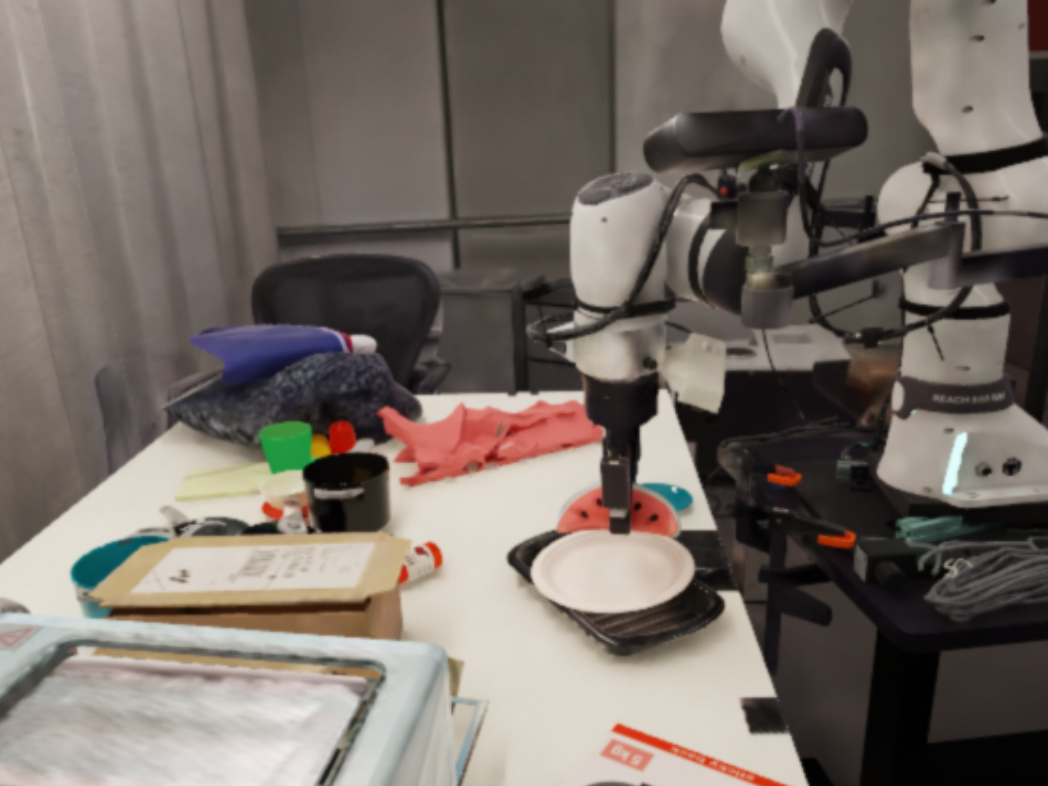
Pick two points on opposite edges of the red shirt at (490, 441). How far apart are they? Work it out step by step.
Physical span: about 31.5 cm
Edges: (406, 446), (600, 436)
Span in pixels = sqrt((600 - 406)^2 + (446 - 436)^2) = 194 px
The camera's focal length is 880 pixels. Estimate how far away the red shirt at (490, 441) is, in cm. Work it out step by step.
Depth = focal length * physical span / span in pixels = 880 * 31.5 / 194 = 142.9 cm
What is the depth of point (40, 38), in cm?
167.3
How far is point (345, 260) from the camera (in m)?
2.38
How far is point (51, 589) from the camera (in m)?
1.05
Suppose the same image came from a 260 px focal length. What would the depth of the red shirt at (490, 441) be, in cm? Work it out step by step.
Depth = focal length * physical span / span in pixels = 260 * 31.5 / 194 = 42.2 cm
